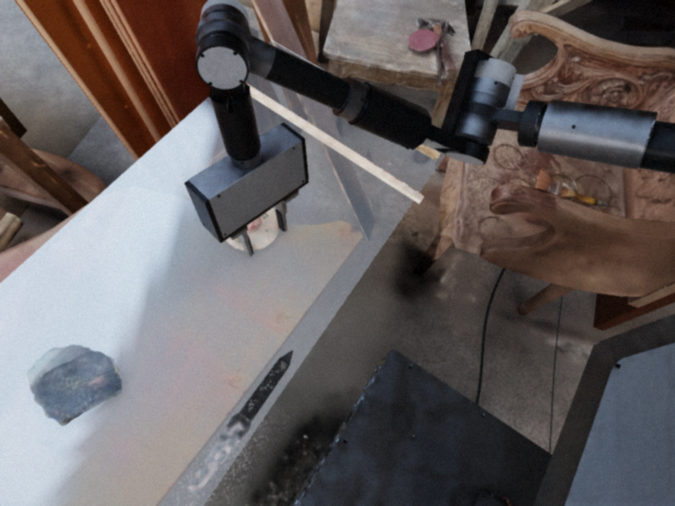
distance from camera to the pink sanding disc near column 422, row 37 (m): 1.447
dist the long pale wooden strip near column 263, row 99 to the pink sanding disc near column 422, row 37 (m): 0.861
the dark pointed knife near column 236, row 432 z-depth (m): 0.583
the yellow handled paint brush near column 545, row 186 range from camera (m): 1.250
